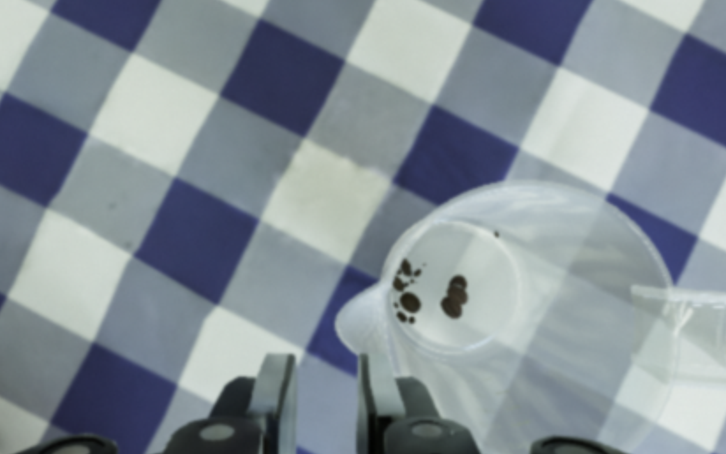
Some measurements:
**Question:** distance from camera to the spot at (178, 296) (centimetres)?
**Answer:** About 22.7 centimeters from the camera.

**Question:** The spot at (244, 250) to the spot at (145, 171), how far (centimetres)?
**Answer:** roughly 5.7 centimeters

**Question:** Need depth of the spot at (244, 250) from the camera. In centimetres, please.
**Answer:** Roughly 22.8 centimeters from the viewpoint.

